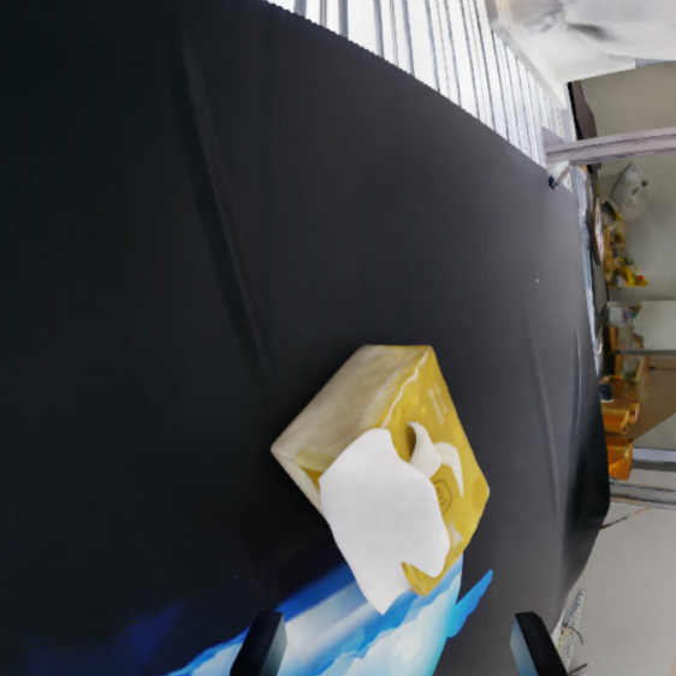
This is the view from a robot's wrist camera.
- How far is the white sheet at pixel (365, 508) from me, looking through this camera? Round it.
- 7 inches.
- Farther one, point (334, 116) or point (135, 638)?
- Point (334, 116).
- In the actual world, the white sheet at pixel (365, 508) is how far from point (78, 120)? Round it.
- 8 inches.
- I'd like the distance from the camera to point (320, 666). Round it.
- 9 inches.
